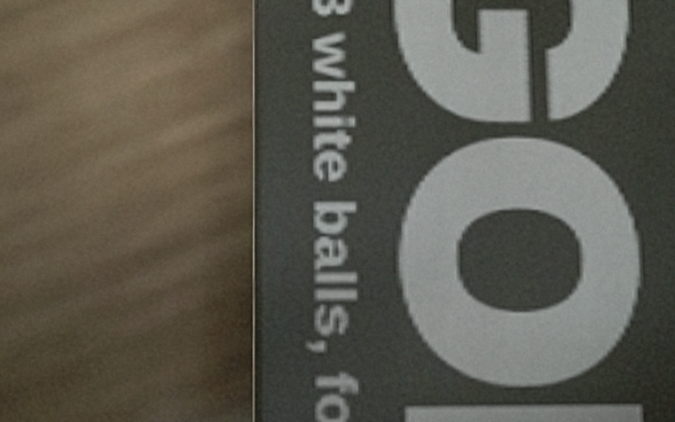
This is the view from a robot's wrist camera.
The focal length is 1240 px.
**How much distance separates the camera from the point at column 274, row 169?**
4.2 in

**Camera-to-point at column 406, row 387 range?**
4.2 in

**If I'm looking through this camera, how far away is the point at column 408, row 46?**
4.3 in

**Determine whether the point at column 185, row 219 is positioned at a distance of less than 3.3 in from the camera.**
No

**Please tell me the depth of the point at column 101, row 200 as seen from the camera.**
5.7 in

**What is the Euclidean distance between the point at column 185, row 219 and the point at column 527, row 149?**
2.0 in

